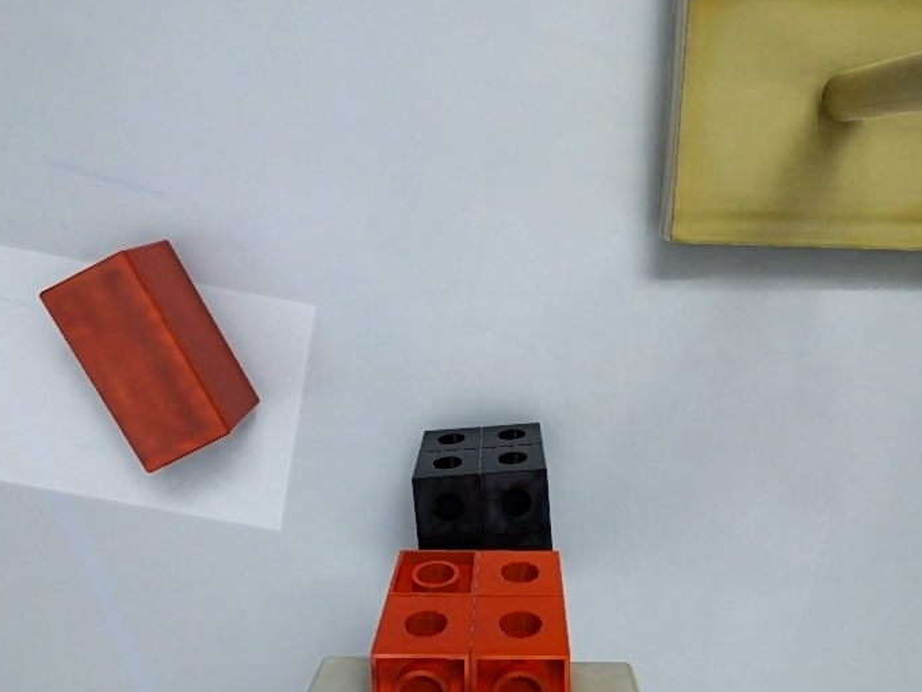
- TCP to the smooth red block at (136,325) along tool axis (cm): 4.0
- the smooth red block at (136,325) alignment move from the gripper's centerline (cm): 9.8 left / 8.2 up
